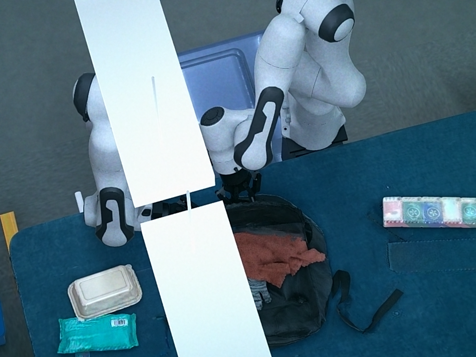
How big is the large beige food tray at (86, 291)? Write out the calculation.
Real size ≈ 19.2 cm
Opposite edges: (71, 303), (138, 281)
Size in pixels = √((138 - 71)² + (303 - 281)²) = 71 px
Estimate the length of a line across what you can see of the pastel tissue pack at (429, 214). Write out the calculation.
Real size ≈ 8.4 cm
Opposite edges: (429, 197), (429, 227)
Size in pixels = 227 - 197 = 30 px
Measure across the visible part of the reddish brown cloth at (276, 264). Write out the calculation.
Real size ≈ 13.2 cm
Opposite edges: (274, 285), (280, 237)
Size in pixels = √((280 - 274)² + (285 - 237)²) = 48 px
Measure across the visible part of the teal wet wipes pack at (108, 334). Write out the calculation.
Real size ≈ 20.5 cm
Opposite edges: (60, 339), (135, 332)
Size in pixels = √((135 - 60)² + (339 - 332)²) = 75 px
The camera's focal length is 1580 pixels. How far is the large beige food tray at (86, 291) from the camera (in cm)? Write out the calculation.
Depth = focal length · real size / size in pixels = 1580 · 19.2 / 71 = 427.3 cm
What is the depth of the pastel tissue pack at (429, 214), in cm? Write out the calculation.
Depth = focal length · real size / size in pixels = 1580 · 8.4 / 30 = 442.4 cm
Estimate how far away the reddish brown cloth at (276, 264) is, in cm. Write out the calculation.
Depth = focal length · real size / size in pixels = 1580 · 13.2 / 48 = 434.5 cm
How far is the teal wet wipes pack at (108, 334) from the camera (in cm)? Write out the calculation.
Depth = focal length · real size / size in pixels = 1580 · 20.5 / 75 = 431.9 cm
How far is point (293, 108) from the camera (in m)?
4.41
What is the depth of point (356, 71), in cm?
414.0
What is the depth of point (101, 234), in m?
4.06
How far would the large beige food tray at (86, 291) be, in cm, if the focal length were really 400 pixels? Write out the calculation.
Depth = focal length · real size / size in pixels = 400 · 19.2 / 71 = 108.2 cm
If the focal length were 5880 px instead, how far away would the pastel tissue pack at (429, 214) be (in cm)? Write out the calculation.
Depth = focal length · real size / size in pixels = 5880 · 8.4 / 30 = 1646.4 cm
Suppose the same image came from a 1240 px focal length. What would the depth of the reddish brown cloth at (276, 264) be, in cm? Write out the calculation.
Depth = focal length · real size / size in pixels = 1240 · 13.2 / 48 = 341.0 cm
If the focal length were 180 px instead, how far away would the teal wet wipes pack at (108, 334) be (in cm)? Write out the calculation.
Depth = focal length · real size / size in pixels = 180 · 20.5 / 75 = 49.2 cm
